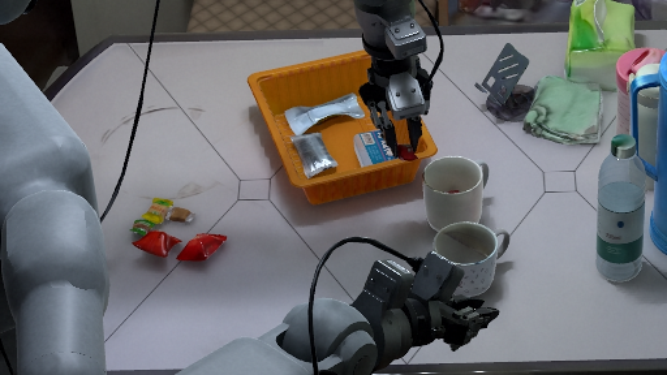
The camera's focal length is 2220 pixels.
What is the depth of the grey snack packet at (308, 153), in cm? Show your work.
True span ≈ 4.0 cm
Opposite edges: (299, 157), (325, 146)
Span in the image = √((325 - 299)² + (157 - 146)²) = 28 px
Distance from the camera = focal length · true span / span in the image = 2220 · 4.0 / 28 = 317.1 cm
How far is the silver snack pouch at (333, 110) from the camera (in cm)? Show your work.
True span ≈ 10.3 cm
Opposite edges: (288, 123), (358, 104)
Span in the image = √((358 - 288)² + (123 - 104)²) = 73 px
Distance from the camera = focal length · true span / span in the image = 2220 · 10.3 / 73 = 313.2 cm
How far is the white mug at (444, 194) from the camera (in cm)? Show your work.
True span ≈ 7.8 cm
Opposite edges: (423, 194), (483, 194)
Span in the image = 483 - 423 = 60 px
Distance from the camera = focal length · true span / span in the image = 2220 · 7.8 / 60 = 288.6 cm
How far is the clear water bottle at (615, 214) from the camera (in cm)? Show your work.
True span ≈ 6.0 cm
Opposite edges: (596, 214), (644, 216)
Span in the image = √((644 - 596)² + (216 - 214)²) = 48 px
Distance from the camera = focal length · true span / span in the image = 2220 · 6.0 / 48 = 277.5 cm
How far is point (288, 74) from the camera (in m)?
3.15
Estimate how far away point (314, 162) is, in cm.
306.4
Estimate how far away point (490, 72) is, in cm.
313.7
